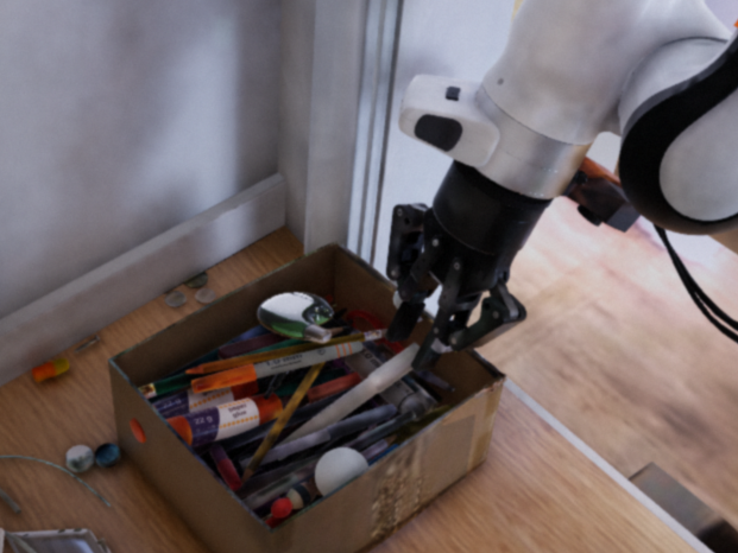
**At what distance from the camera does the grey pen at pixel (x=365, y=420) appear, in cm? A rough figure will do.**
roughly 93cm

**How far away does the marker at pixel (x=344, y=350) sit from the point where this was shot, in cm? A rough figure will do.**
roughly 96cm

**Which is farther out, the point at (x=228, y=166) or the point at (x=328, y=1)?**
the point at (x=228, y=166)

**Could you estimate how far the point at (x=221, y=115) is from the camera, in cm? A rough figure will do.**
roughly 103cm

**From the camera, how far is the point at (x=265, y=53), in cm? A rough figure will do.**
roughly 102cm

